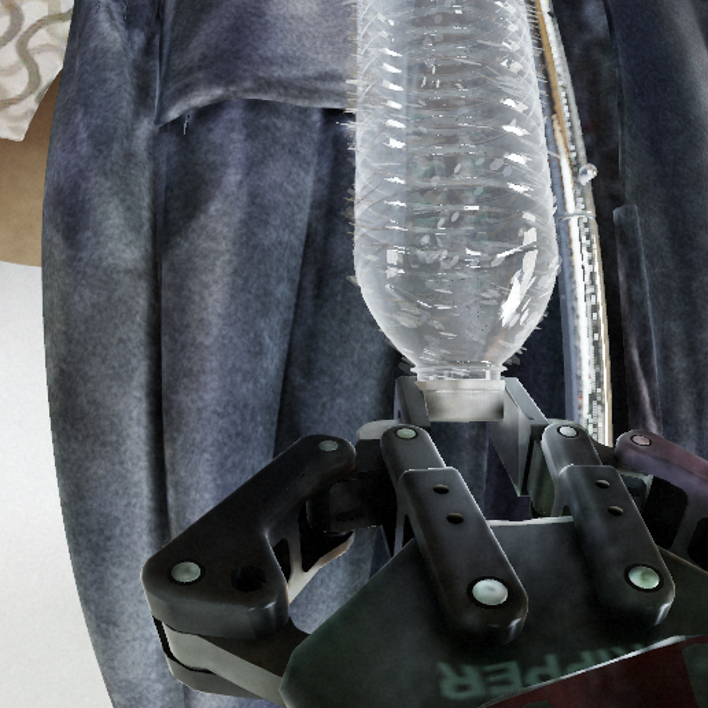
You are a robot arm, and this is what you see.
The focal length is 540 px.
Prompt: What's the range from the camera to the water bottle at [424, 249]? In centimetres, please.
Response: 13.8 cm

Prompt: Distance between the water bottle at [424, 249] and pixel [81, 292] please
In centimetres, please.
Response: 17.7 cm

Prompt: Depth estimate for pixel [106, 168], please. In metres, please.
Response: 0.238 m

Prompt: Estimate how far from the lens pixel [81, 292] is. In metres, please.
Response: 0.234 m

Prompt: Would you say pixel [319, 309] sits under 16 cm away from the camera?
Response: No

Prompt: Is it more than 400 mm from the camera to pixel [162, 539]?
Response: No

